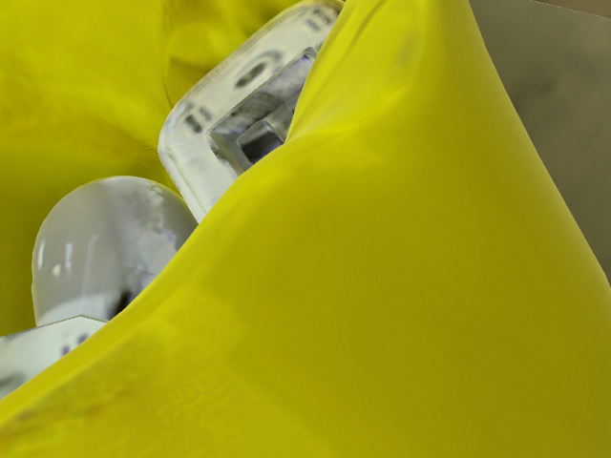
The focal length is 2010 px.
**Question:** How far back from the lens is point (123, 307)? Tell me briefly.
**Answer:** 49.6cm, roughly.

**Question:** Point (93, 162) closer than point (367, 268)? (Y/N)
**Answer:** N

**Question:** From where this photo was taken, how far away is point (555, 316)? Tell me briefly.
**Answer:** 40.7cm or so.

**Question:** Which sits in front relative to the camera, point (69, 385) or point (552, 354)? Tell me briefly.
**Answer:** Point (69, 385), I think.

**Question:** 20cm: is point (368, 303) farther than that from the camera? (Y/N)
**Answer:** Y

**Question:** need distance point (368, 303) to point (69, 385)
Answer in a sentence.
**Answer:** They're about 6.4cm apart.

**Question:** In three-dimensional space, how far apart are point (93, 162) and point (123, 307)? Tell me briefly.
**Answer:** 6.9cm or so.

